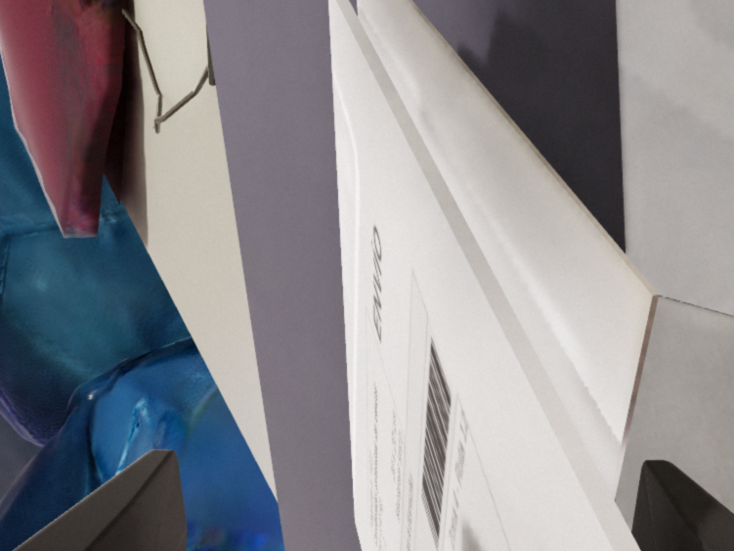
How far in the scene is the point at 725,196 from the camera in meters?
0.149

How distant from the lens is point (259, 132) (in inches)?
11.07

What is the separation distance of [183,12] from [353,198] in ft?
0.875

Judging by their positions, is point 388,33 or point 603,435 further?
point 388,33

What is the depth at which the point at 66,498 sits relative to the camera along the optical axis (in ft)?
2.051

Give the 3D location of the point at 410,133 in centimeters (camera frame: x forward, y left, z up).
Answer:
(13.8, -0.6, 2.0)

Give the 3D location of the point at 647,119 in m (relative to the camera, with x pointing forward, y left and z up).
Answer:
(0.160, -0.045, 0.025)

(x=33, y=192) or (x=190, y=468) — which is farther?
(x=33, y=192)

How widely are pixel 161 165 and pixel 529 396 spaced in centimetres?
44.2

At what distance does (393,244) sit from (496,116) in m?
0.046

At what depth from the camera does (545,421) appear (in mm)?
95

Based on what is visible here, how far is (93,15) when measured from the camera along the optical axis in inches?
19.77

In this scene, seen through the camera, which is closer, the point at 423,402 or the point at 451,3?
the point at 423,402

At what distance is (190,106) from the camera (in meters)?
0.448

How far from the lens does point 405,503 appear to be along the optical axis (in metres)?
0.182

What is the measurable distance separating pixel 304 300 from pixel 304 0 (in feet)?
0.276

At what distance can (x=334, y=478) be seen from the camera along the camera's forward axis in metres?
0.294

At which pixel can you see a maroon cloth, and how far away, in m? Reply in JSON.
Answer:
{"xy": [75, 140], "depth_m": 0.535}
